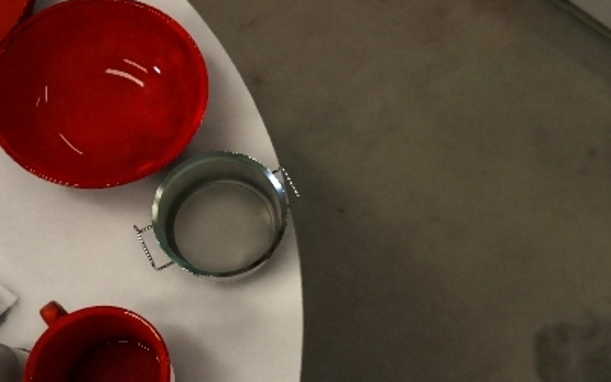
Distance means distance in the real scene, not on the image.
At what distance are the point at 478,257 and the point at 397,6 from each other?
1.885 ft

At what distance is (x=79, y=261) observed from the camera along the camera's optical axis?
567 millimetres

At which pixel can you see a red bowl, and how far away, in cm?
[88, 75], 61.6 cm

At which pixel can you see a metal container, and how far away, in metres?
[248, 216], 0.586 metres

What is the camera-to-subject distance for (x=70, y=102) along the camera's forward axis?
1.996 ft

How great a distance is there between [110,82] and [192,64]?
81 millimetres

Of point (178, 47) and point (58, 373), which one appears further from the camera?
point (178, 47)

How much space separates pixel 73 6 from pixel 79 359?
27.3 centimetres

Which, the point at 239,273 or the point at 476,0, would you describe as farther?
the point at 476,0

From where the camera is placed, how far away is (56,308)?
49.1cm

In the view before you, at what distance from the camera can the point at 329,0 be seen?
155.1cm

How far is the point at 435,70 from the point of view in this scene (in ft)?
4.934

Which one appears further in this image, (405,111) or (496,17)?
(496,17)

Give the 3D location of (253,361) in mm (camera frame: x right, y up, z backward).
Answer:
(-39, -129, -545)

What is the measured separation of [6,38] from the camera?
1.870 ft

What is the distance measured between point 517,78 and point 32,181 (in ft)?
3.801

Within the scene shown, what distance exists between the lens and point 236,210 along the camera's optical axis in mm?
587

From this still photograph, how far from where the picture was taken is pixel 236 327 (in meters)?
0.554

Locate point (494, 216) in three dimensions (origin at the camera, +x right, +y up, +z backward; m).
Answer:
(0.371, -0.050, -1.391)
